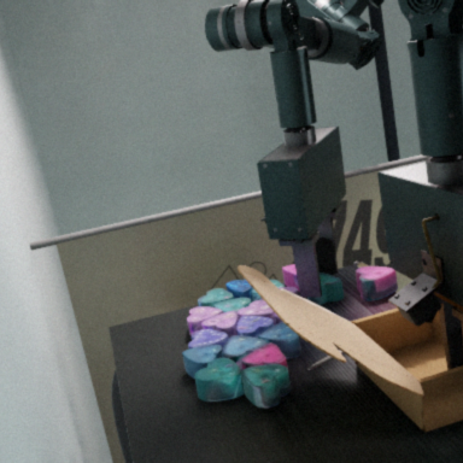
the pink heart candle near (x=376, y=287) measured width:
1.9 inches.
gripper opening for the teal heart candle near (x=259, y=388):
1.7 inches.
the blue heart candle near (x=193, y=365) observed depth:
26.3 inches.
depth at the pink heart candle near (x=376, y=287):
30.4 inches.
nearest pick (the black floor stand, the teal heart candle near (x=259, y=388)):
The teal heart candle.
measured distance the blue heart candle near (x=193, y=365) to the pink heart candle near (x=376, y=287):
9.2 inches.
